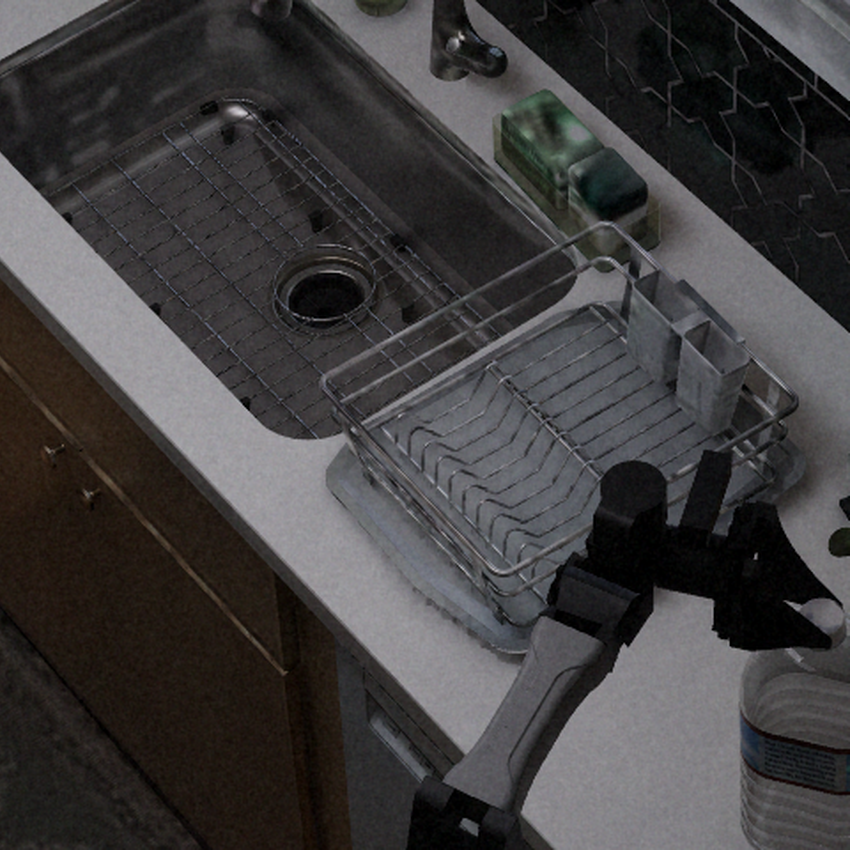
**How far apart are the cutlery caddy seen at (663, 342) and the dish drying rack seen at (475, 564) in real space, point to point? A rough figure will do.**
Around 0.3 metres, point to point.

